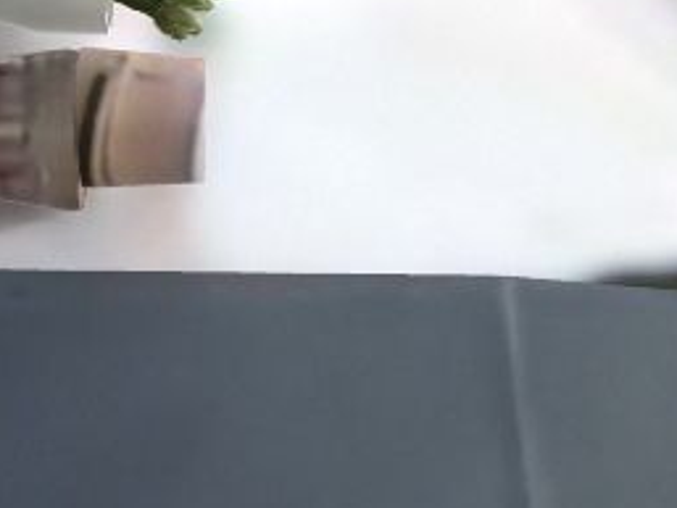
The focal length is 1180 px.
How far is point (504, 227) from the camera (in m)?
0.540
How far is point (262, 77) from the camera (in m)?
0.555
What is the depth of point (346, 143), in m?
0.547
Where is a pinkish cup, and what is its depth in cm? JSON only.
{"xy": [119, 103], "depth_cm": 46.1}
